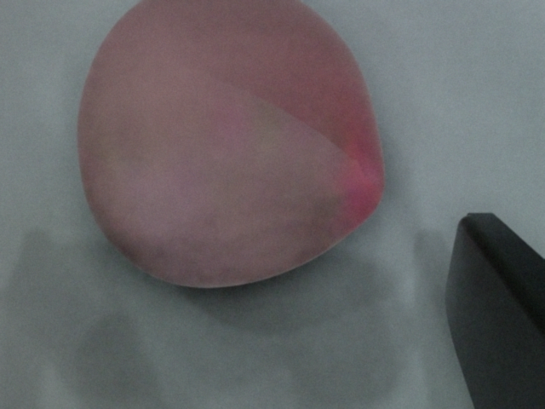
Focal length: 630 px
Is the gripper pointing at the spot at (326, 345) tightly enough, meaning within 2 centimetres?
no
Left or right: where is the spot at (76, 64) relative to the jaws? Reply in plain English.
For the spot at (76, 64), it's left.
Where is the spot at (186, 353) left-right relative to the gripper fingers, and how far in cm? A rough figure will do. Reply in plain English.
My estimate is 1 centimetre to the left.
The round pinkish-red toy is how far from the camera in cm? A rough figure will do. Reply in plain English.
Depth: 11 centimetres.
